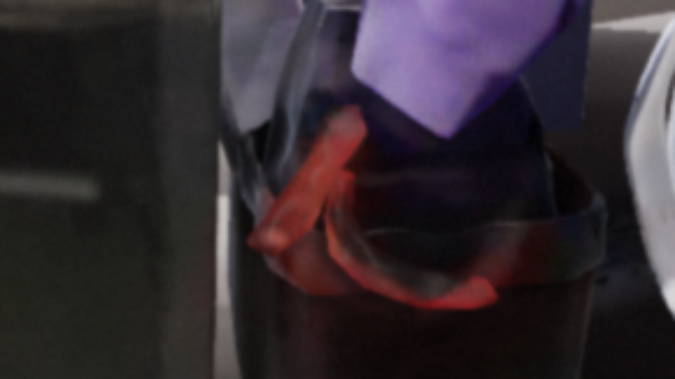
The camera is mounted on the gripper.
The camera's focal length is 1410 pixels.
Which one's further back, the spot at column 359, row 322 or the spot at column 648, row 77? The spot at column 359, row 322
For the log: distance between the black bin at column 385, row 191 and the spot at column 289, row 66? Approx. 0.121 meters
Find the distance between the spot at column 543, row 38 and the camera. Approx. 0.890 meters
Report the depth value at the spot at column 464, row 43. Approx. 0.860 meters
